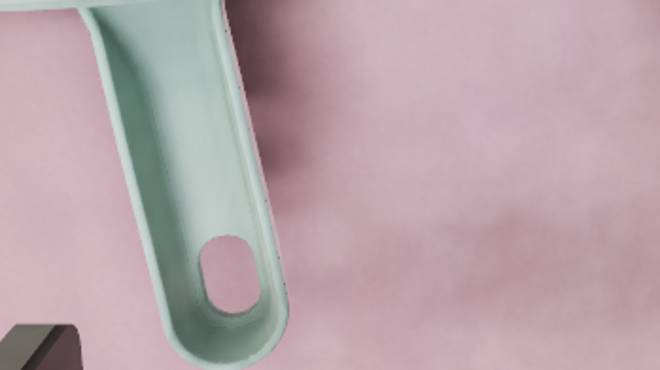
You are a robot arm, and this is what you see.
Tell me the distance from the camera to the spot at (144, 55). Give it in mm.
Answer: 204 millimeters.
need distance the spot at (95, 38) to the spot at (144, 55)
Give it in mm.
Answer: 11 millimeters.
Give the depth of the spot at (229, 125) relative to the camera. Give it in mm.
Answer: 209 millimeters.
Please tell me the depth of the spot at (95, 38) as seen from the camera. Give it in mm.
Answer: 195 millimeters.
